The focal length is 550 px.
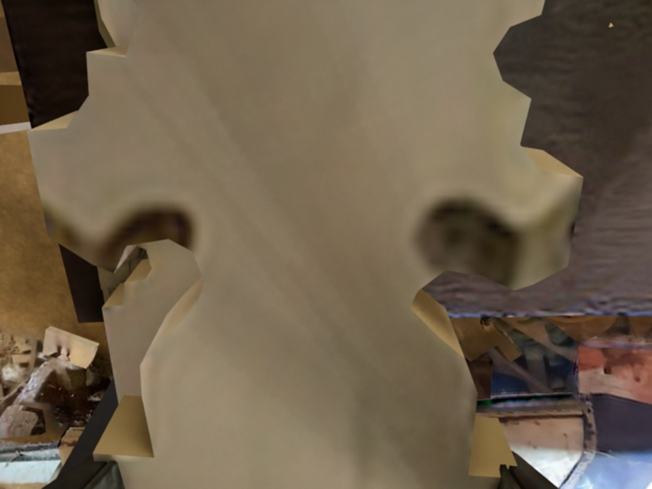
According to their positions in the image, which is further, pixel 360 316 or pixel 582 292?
pixel 582 292

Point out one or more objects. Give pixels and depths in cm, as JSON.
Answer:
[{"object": "small cream block", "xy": [68, 347], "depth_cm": 84.5}]

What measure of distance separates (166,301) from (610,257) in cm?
11.6

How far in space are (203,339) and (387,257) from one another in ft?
0.09

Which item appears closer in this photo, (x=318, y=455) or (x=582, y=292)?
(x=318, y=455)

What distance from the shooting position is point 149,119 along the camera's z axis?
0.06 m

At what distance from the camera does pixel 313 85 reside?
6.1 cm

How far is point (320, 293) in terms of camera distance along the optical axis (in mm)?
71

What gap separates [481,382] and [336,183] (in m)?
0.92

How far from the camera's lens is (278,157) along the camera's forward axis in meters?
0.06

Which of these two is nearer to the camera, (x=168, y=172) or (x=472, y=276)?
(x=168, y=172)

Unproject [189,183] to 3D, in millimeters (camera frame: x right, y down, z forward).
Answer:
(-16, -7, 65)

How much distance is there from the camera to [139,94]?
61 millimetres

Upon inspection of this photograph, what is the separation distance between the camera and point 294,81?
61mm

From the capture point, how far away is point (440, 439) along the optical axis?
80 mm

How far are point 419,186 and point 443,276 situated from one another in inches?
3.52

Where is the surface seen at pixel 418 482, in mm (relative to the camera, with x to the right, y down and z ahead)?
(14, 36, 84)

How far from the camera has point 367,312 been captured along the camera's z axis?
0.237 ft
